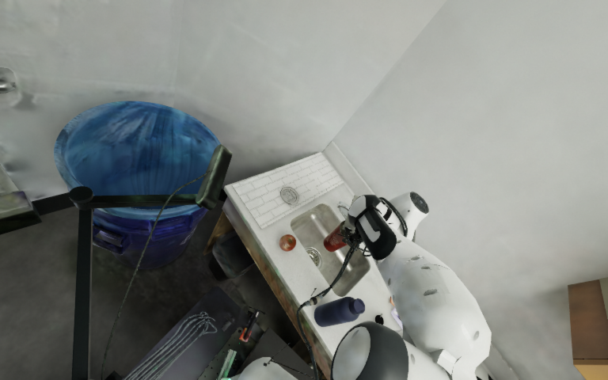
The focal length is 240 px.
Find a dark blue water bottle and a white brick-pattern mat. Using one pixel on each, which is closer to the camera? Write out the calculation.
Dark blue water bottle: pixel (333, 311), depth ≈ 78.4 cm
White brick-pattern mat: pixel (304, 181), depth ≈ 120.1 cm
Comparison: 78.4 < 120.1
Answer: dark blue water bottle
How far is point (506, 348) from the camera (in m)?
1.053
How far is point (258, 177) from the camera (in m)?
1.081
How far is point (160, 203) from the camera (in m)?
0.587
